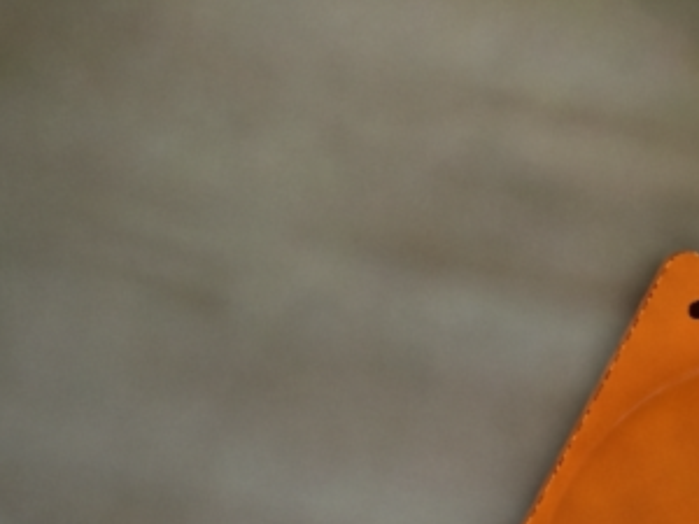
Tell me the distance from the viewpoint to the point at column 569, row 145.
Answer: 310 millimetres
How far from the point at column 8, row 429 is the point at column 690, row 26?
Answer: 188 millimetres
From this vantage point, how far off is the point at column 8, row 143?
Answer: 317 millimetres
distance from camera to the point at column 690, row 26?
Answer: 305 millimetres
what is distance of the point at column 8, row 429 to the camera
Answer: 326 millimetres
